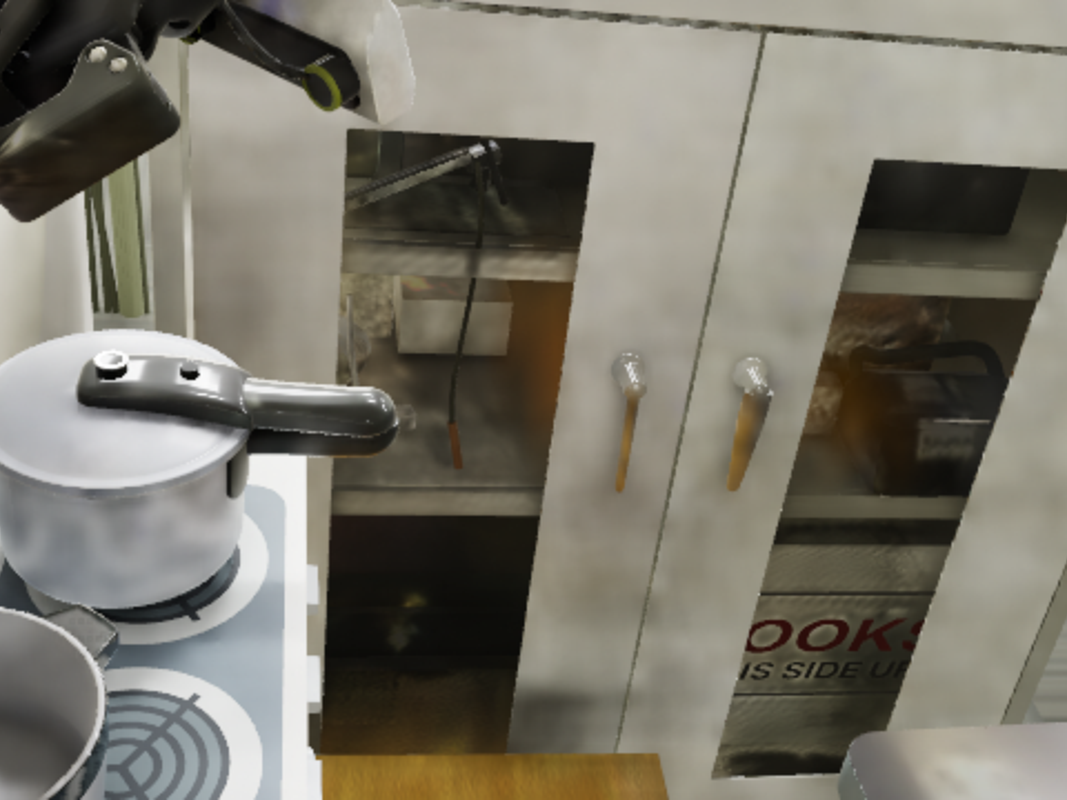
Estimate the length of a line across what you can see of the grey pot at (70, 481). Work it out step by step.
Actual size ≈ 13.0 cm
Edges: (90, 331), (239, 535)
Apparent size = √((239 - 90)² + (535 - 331)²) = 253 px
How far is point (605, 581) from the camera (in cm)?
134.1
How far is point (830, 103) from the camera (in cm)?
109.6
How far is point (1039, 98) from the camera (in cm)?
112.0
